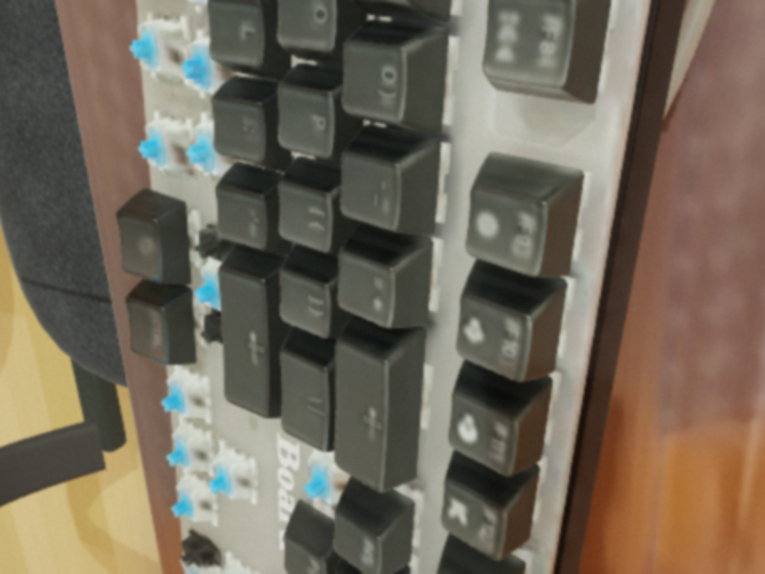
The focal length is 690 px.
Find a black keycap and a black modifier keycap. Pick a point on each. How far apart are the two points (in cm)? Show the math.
Black keycap: pixel (164, 255), depth ≈ 17.7 cm
Black modifier keycap: pixel (146, 305), depth ≈ 18.4 cm
Difference across the image ≈ 1.5 cm
Depth difference = 18.4 − 17.7 = 0.7 cm
Straight-line distance = √(difference across the image² + depth difference²) = √(1.5² + 0.7²) = 1.7 cm
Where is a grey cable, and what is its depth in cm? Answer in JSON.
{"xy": [702, 4], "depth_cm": 11.8}
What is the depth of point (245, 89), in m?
0.146
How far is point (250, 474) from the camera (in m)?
0.201
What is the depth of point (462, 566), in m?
0.143
